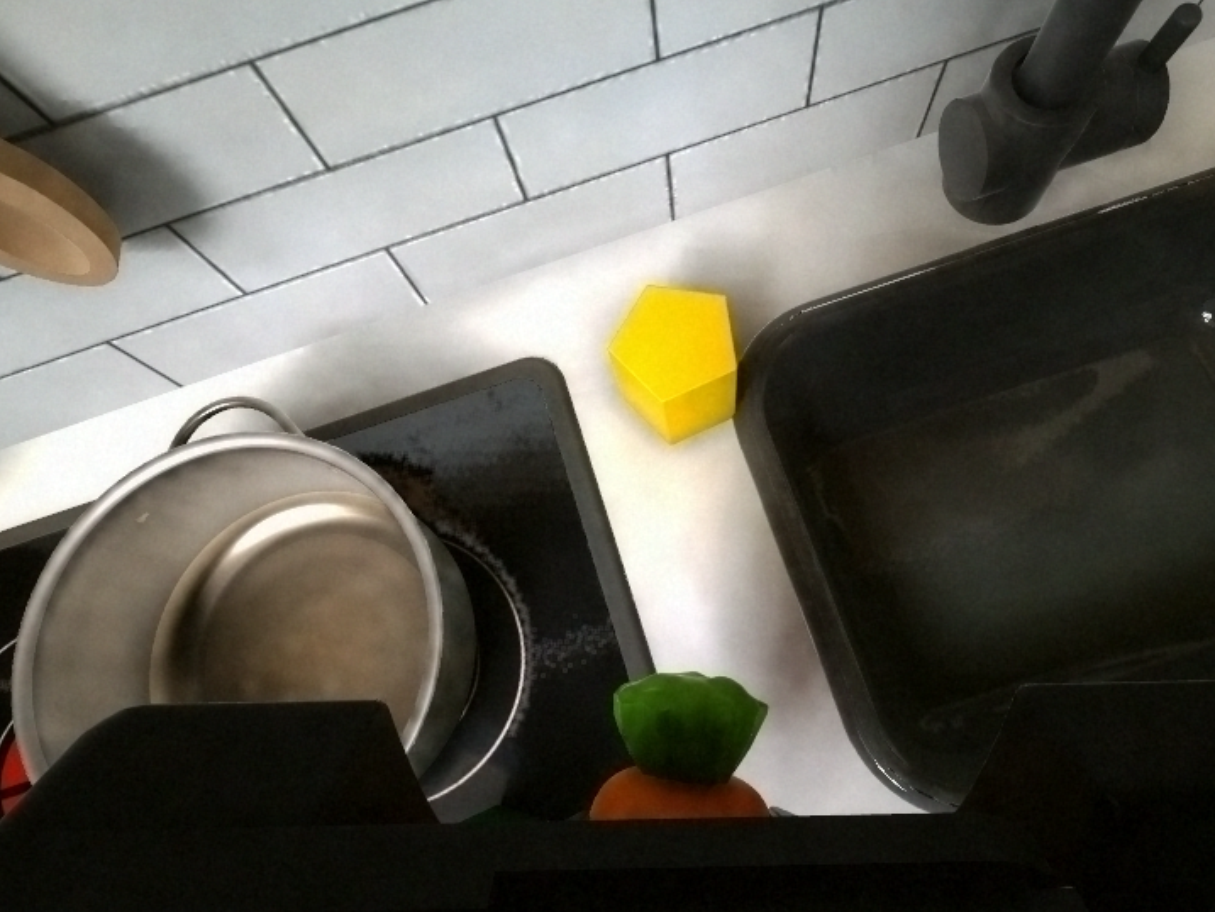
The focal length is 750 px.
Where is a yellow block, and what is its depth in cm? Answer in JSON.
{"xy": [676, 361], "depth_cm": 22.7}
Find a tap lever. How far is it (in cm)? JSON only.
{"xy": [1156, 72], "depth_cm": 23.4}
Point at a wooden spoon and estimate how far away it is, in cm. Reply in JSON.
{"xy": [56, 226], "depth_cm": 17.3}
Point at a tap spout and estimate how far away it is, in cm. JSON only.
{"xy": [1051, 77], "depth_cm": 21.7}
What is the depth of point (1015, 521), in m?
0.306
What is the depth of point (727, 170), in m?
0.267
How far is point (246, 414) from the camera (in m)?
0.280
